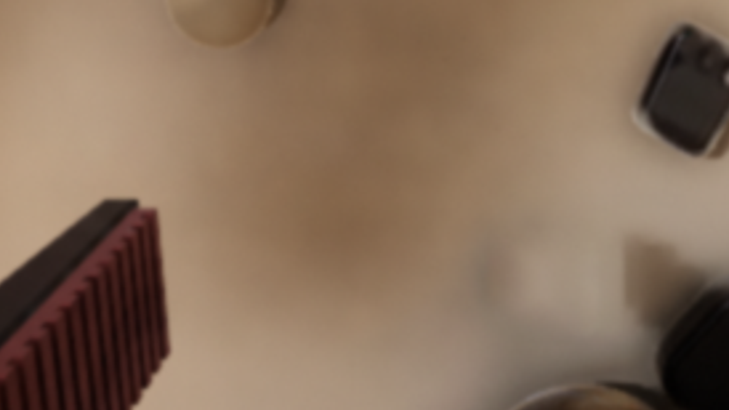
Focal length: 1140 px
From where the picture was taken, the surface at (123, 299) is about 0.147 m away.
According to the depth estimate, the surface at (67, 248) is 0.143 m from the camera.
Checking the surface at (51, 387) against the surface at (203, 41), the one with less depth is the surface at (51, 387).
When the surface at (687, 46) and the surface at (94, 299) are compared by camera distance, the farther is the surface at (687, 46).
